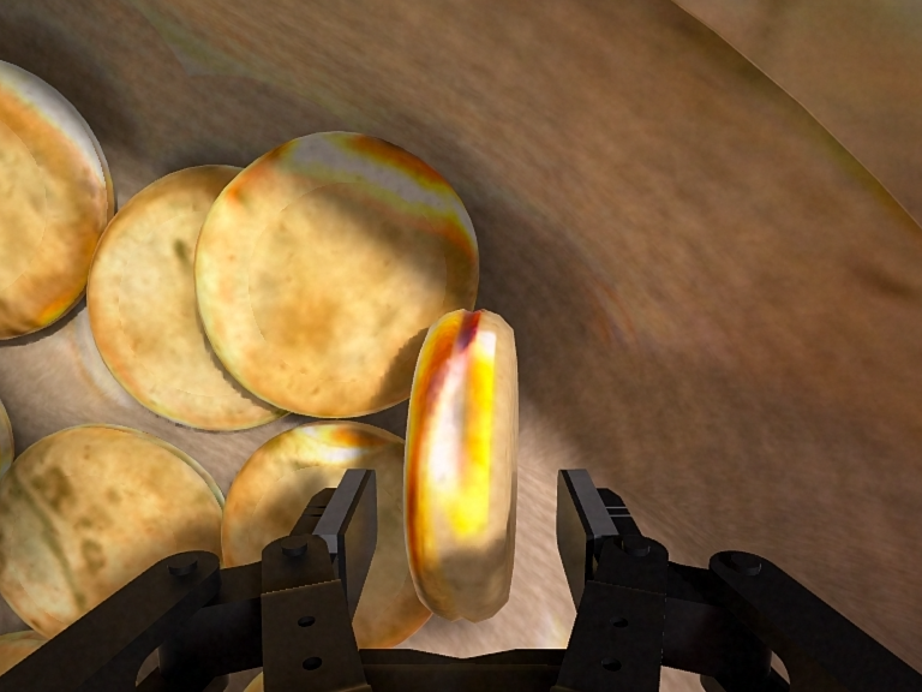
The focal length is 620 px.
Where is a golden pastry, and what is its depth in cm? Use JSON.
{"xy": [455, 495], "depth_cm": 15.1}
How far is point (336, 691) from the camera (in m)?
0.074
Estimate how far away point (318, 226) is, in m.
0.194
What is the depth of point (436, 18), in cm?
15.0
